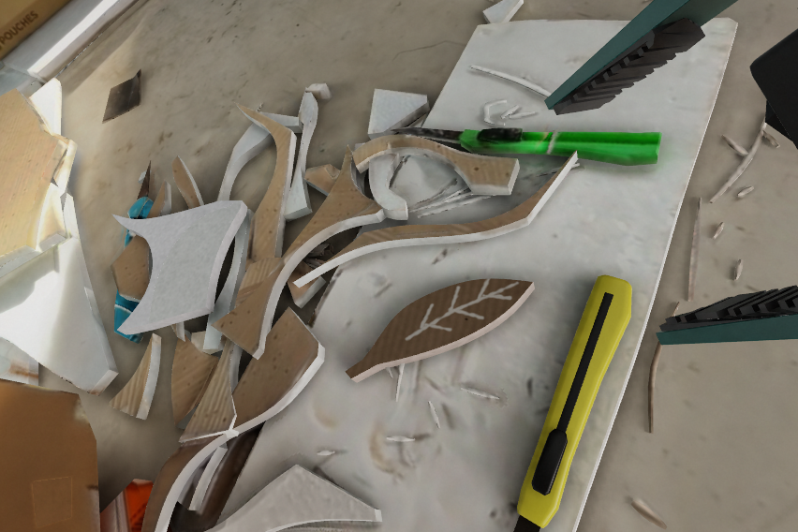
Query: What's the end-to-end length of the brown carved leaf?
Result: 4 inches
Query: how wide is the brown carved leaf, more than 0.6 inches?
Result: yes
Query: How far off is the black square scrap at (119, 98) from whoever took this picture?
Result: 25 inches
